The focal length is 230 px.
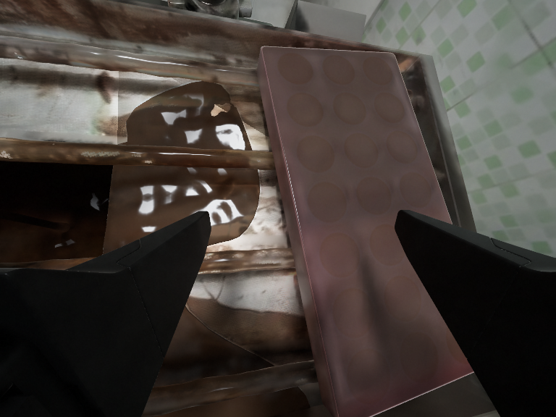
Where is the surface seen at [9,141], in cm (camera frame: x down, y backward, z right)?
(-4.5, -15.5, -17.9)

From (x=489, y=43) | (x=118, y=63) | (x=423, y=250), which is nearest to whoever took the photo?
(x=423, y=250)

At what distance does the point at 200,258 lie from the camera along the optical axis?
9.6 centimetres

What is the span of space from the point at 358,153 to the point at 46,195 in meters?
0.357

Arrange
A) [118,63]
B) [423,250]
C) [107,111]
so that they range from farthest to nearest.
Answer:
[107,111] → [118,63] → [423,250]

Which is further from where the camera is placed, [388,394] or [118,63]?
[118,63]

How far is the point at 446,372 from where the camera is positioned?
161mm

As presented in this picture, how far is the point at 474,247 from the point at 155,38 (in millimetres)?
274

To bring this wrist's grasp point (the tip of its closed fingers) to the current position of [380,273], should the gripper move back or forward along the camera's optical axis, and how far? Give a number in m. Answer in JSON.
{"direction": "forward", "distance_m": 0.057}

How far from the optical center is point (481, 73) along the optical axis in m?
0.797

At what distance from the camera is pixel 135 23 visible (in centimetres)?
19.6

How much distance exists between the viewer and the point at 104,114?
21.0 centimetres

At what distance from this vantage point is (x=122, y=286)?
0.184 feet

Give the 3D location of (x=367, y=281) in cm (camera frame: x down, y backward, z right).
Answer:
(5.1, -16.3, 6.3)

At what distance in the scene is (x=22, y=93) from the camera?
0.645 ft

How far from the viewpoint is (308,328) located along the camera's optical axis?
0.548ft

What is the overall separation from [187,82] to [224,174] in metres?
0.098

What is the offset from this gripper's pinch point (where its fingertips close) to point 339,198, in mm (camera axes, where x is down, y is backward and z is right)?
(-13, -64, 34)

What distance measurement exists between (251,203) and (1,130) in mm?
213

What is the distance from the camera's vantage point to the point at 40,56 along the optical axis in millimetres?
178

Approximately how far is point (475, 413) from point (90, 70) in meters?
0.418

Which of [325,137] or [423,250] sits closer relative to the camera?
[423,250]

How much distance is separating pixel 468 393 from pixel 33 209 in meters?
0.480

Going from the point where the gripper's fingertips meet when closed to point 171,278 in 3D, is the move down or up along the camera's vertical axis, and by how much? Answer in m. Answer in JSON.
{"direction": "down", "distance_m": 0.017}

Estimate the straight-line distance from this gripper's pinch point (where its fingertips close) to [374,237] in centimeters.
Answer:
8.8

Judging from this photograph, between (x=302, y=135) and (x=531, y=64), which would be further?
(x=531, y=64)

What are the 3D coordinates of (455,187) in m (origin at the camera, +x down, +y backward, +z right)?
(-0.020, -0.214, 0.163)
